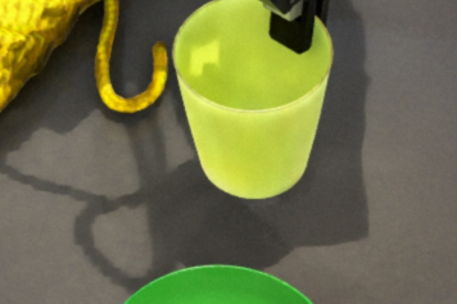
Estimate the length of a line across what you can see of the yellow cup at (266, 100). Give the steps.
Real span: about 7.3 cm
Edge pixels: (178, 80), (320, 113)
Span in the image = sqrt((320 - 178)^2 + (113 - 80)^2) = 146 px
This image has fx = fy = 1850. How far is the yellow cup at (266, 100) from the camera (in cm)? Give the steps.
Distance = focal length * real span / span in the image = 1850 * 7.3 / 146 = 92.5 cm
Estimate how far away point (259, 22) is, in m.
0.926
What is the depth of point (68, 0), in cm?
107.9
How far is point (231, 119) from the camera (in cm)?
87.2
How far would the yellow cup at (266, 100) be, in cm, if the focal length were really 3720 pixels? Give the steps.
Distance = focal length * real span / span in the image = 3720 * 7.3 / 146 = 186.0 cm
